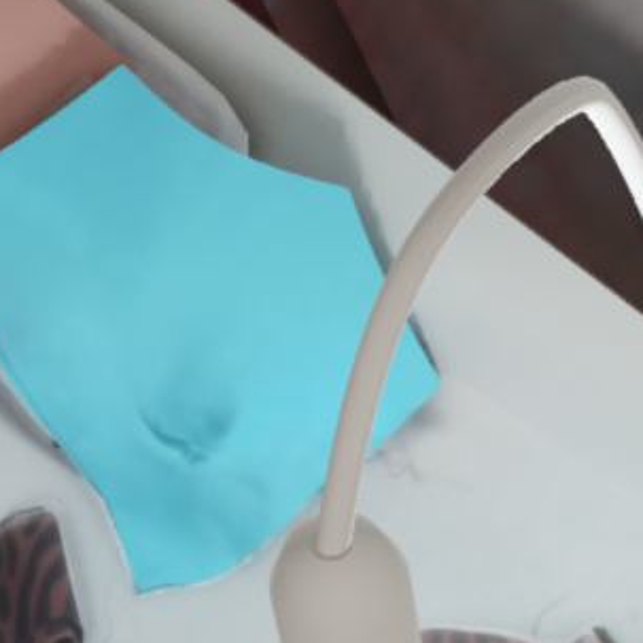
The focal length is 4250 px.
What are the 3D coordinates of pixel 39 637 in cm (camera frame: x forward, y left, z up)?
(161.0, 10.7, -12.0)

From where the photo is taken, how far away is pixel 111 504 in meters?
1.621

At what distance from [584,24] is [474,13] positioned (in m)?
0.139

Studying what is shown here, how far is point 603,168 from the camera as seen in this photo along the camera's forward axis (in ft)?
6.913

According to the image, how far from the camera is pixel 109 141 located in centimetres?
161.7

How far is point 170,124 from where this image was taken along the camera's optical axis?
5.294 feet

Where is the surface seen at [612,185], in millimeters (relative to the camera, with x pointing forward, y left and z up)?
(2122, -145, 68)

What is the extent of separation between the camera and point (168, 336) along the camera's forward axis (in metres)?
1.591

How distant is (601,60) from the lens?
6.391ft

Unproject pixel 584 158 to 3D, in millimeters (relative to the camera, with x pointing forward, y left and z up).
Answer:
(2119, -131, 81)

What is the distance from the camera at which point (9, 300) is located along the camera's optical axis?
5.287ft

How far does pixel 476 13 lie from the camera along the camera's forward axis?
2.049 meters

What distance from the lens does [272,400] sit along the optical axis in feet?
5.240

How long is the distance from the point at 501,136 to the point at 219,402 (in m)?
0.436
